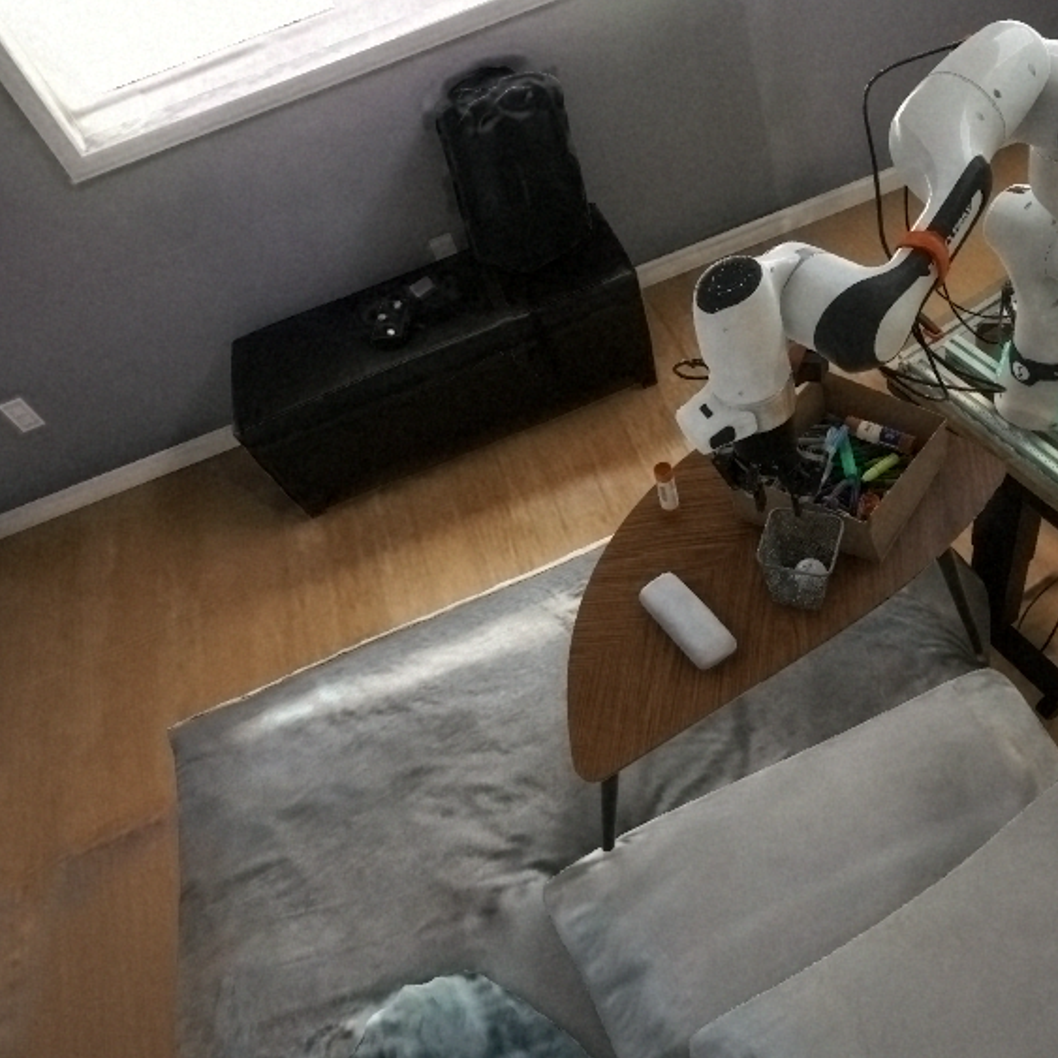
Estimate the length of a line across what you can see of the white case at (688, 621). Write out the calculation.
Real size ≈ 15.3 cm
Edges: (652, 580), (723, 661)
Size in the image = sqrt((723 - 652)^2 + (661 - 580)^2) = 108 px
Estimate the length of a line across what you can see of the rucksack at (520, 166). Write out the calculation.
Real size ≈ 35.3 cm
Edges: (453, 182), (576, 153)
Size in the image = sqrt((576 - 453)^2 + (182 - 153)^2) = 126 px
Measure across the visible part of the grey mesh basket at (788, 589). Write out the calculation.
Real size ≈ 13.6 cm
Edges: (784, 605), (807, 511)
Size in the image = sqrt((807 - 784)^2 + (605 - 511)^2) = 97 px
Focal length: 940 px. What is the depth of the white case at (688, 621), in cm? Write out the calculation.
Distance = focal length * real size / size in the image = 940 * 15.3 / 108 = 133.2 cm
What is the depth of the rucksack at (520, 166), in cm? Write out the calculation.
Distance = focal length * real size / size in the image = 940 * 35.3 / 126 = 263.3 cm
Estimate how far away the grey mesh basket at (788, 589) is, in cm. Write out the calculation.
Distance = focal length * real size / size in the image = 940 * 13.6 / 97 = 131.8 cm
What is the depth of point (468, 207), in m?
2.62
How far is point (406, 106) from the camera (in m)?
2.56
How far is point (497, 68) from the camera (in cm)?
255.9
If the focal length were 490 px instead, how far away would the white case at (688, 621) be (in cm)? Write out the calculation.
Distance = focal length * real size / size in the image = 490 * 15.3 / 108 = 69.4 cm
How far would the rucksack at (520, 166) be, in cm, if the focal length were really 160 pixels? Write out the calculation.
Distance = focal length * real size / size in the image = 160 * 35.3 / 126 = 44.8 cm
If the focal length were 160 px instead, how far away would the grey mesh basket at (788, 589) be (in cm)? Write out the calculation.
Distance = focal length * real size / size in the image = 160 * 13.6 / 97 = 22.4 cm
